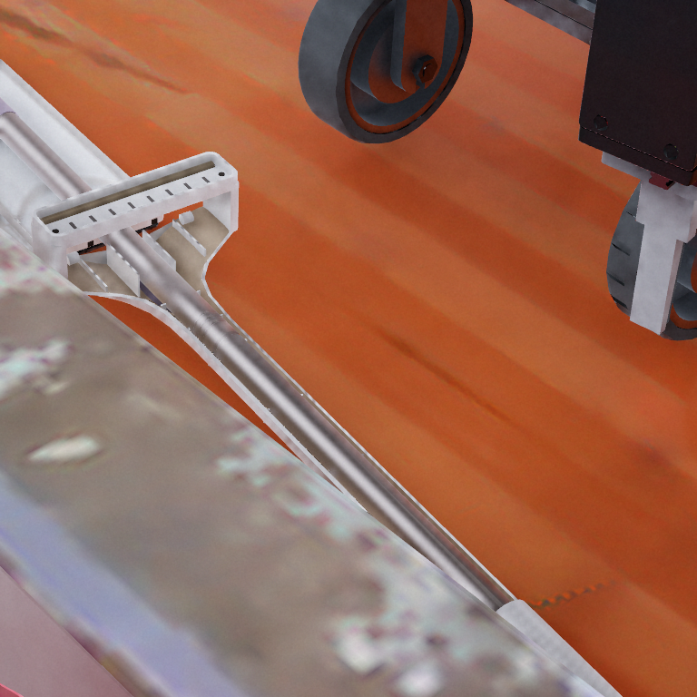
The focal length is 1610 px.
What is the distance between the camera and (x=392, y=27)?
3.997 feet

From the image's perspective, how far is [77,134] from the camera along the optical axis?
127.4cm

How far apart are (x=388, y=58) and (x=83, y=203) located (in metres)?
0.286

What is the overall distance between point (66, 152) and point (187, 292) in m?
0.226

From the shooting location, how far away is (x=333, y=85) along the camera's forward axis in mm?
1207

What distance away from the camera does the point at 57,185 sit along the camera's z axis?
1178mm

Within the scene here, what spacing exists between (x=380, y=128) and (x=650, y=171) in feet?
2.470

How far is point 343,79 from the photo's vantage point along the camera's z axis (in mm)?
1208

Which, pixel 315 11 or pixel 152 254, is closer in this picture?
pixel 152 254

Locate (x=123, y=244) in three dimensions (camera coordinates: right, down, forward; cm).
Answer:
(-15.7, -7.3, 112.3)

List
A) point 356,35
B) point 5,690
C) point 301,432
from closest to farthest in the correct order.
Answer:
point 5,690 → point 301,432 → point 356,35

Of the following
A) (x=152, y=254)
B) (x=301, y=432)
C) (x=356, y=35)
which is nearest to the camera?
(x=301, y=432)

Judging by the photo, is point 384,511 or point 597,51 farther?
point 384,511

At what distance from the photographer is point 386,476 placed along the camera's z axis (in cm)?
97.4

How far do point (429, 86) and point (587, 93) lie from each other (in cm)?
77.9

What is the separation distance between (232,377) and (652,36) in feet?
1.862

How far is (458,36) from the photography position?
4.192 feet

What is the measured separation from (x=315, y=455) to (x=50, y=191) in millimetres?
351

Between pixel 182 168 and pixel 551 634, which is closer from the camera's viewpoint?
pixel 551 634

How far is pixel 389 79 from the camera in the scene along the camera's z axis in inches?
49.10

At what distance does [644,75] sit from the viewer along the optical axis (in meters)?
0.513

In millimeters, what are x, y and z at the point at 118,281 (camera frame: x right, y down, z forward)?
(-160, -47, 1120)

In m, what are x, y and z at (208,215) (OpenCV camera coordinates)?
(-0.101, -0.095, 1.154)
